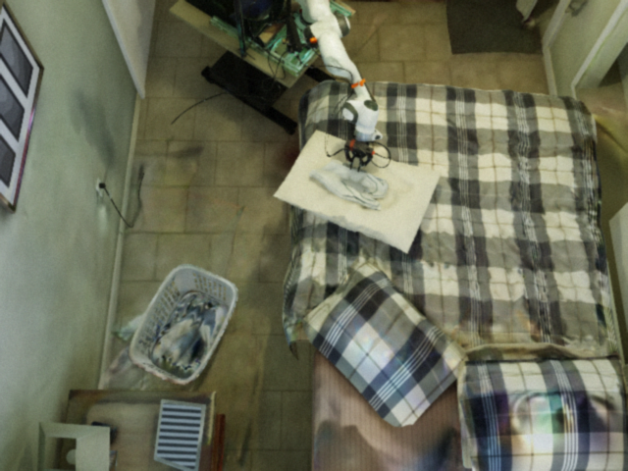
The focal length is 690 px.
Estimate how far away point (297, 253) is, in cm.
335.7
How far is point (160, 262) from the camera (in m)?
3.964
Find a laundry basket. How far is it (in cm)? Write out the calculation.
Position in the image: (183, 287)
Edge pixels: (156, 376), (209, 271)
Apparent size = √((209 - 156)² + (376 - 271)²) = 118 px
True size ≈ 60.7 cm
Distance = focal length × true size / apparent size = 690 × 60.7 / 118 = 354.9 cm
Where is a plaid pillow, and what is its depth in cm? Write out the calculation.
Position in the image: (396, 367)
Edge pixels: (330, 295), (437, 397)
Apparent size = √((437 - 330)² + (397 - 295)²) = 148 px
True size ≈ 65.2 cm
Distance = focal length × true size / apparent size = 690 × 65.2 / 148 = 304.0 cm
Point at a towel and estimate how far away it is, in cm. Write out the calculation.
Position in the image: (365, 190)
Edge pixels: (315, 169), (384, 196)
Apparent size = √((384 - 315)² + (196 - 169)²) = 74 px
True size ≈ 35.4 cm
Distance = focal length × true size / apparent size = 690 × 35.4 / 74 = 330.1 cm
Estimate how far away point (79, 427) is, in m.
2.667
